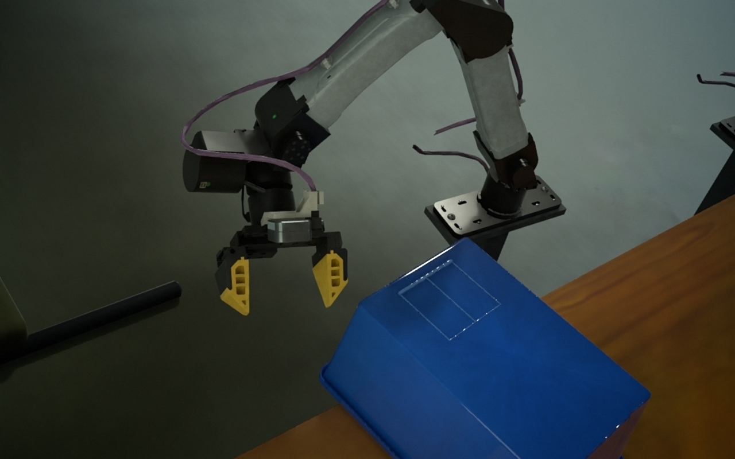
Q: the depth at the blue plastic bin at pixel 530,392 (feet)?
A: 3.0 ft
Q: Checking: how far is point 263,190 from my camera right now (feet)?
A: 3.5 ft
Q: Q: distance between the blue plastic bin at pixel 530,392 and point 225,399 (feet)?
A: 4.2 ft
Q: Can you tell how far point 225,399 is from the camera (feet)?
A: 6.8 ft
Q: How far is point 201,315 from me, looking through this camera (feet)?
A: 7.3 ft
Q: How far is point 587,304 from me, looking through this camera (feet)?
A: 4.0 ft
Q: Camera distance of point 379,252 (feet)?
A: 8.1 ft
